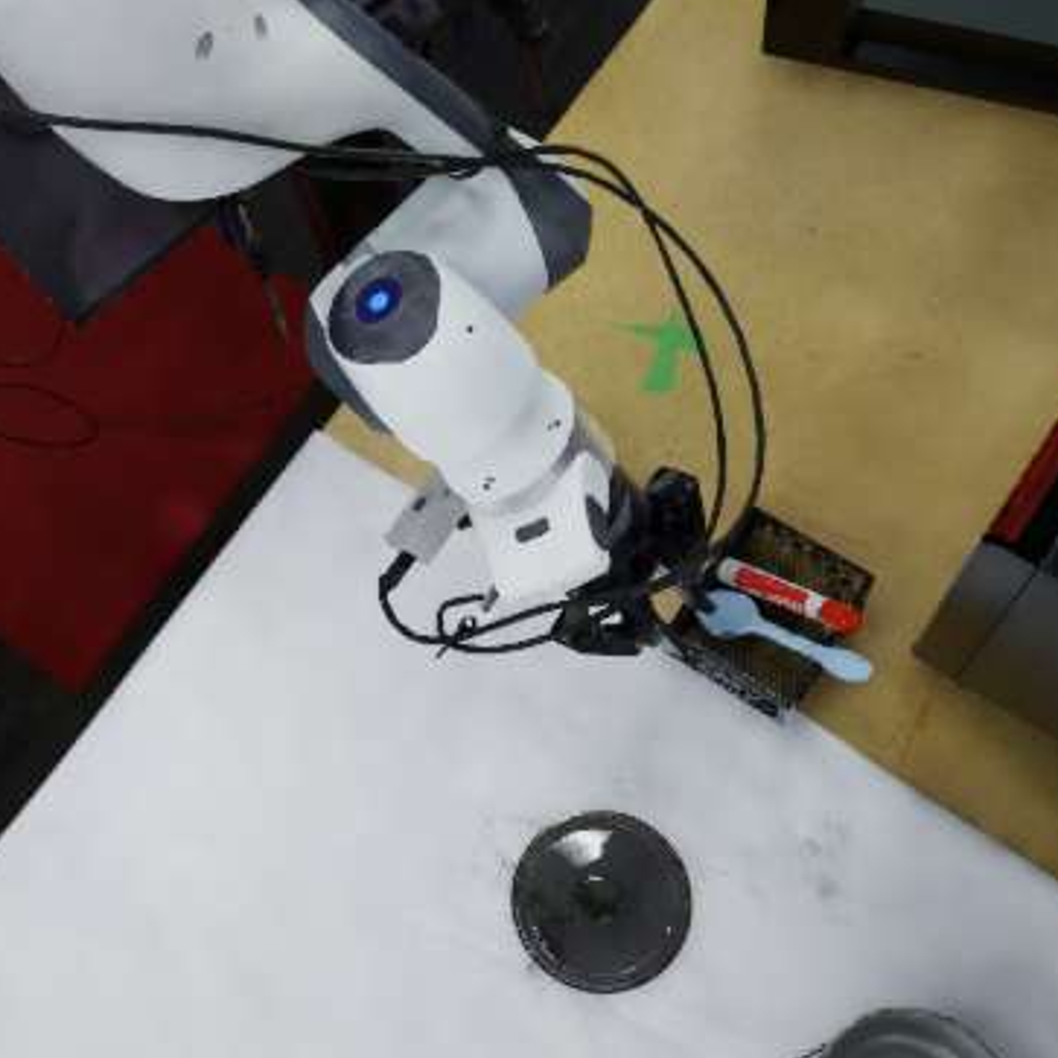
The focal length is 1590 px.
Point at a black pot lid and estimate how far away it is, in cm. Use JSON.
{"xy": [563, 904], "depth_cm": 108.5}
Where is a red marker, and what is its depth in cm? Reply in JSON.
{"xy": [797, 598], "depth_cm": 108.0}
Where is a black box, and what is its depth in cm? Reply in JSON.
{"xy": [680, 616], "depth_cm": 111.0}
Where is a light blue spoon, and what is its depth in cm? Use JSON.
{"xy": [730, 616], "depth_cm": 112.8}
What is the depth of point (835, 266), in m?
1.214
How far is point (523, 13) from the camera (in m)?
1.256
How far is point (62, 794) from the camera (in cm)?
119.5
